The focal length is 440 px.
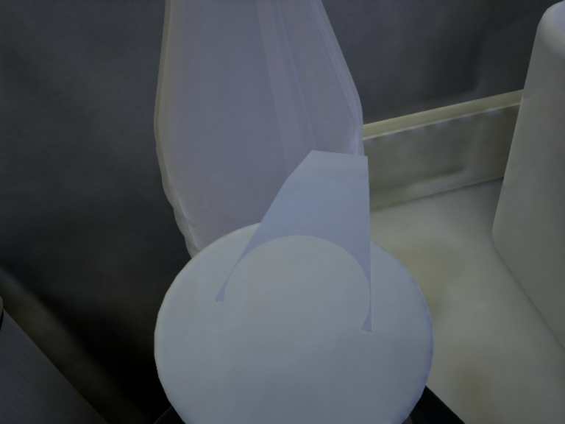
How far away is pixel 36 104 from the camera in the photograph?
207mm

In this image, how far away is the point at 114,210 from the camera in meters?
0.27

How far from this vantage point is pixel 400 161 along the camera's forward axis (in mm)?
277

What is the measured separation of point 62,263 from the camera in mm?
285

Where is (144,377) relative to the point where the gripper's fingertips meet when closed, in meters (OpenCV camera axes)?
(-0.136, 0.114, 0.315)

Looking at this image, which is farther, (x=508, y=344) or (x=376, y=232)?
(x=376, y=232)

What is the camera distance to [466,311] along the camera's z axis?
0.824 feet

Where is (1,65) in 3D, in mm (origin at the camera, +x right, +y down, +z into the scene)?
(-121, -63, 191)

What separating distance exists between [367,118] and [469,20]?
7.2 centimetres

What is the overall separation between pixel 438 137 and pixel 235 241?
9.36 inches

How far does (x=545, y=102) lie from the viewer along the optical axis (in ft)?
0.64

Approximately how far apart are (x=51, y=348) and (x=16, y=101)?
0.729 feet

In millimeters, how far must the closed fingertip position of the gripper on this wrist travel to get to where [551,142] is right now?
164

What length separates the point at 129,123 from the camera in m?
0.23

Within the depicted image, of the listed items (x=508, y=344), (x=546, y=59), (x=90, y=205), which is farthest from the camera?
(x=90, y=205)

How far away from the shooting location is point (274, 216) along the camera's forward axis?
6.4 cm

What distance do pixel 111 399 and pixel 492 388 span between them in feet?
1.17

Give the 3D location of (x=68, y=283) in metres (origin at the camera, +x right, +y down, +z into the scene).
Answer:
(-0.145, 0.048, 0.300)

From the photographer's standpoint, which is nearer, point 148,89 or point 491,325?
point 148,89

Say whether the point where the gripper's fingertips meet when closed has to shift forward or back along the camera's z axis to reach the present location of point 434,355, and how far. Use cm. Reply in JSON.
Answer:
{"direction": "forward", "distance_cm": 13.0}

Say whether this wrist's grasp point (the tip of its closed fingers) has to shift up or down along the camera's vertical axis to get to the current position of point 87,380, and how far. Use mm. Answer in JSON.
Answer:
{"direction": "down", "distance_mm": 108}

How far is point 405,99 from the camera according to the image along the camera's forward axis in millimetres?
260

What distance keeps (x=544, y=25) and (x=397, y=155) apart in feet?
0.34

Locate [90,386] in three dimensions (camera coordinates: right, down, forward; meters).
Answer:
(-0.175, 0.160, 0.407)

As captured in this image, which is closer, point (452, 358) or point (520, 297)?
point (452, 358)

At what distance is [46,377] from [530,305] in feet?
1.03

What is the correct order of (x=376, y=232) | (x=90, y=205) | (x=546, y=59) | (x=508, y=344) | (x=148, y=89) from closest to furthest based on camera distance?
1. (x=546, y=59)
2. (x=148, y=89)
3. (x=508, y=344)
4. (x=90, y=205)
5. (x=376, y=232)
